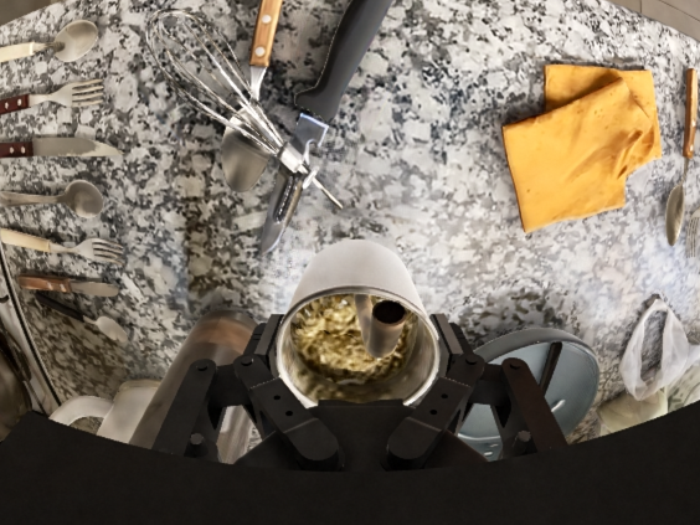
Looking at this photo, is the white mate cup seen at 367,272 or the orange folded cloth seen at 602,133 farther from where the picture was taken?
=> The orange folded cloth.
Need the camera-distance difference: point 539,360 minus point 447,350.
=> Approx. 6.7 inches.
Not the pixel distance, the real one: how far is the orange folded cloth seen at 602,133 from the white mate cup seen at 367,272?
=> Approx. 8.7 inches.
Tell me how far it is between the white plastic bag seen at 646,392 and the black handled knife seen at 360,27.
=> Approx. 19.1 inches.
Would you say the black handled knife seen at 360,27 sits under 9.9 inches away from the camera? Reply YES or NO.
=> YES.
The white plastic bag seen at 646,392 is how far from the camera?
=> Approx. 12.8 inches.
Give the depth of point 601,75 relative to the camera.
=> Approx. 8.6 inches.
